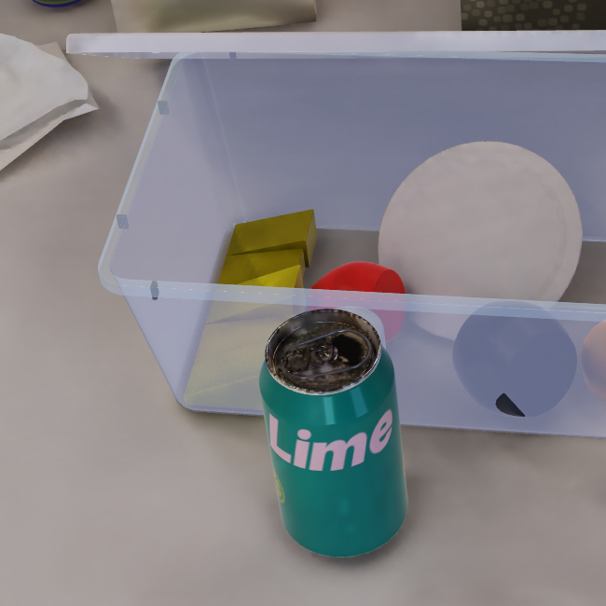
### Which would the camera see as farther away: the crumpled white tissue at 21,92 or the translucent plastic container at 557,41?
The crumpled white tissue

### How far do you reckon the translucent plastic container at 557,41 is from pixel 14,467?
Approx. 0.36 meters

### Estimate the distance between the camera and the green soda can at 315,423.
Approx. 0.93 meters

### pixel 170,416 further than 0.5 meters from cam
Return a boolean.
True

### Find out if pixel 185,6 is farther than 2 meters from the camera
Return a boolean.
False

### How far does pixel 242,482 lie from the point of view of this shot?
Approx. 1.05 meters

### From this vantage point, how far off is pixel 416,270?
Approx. 1.12 meters

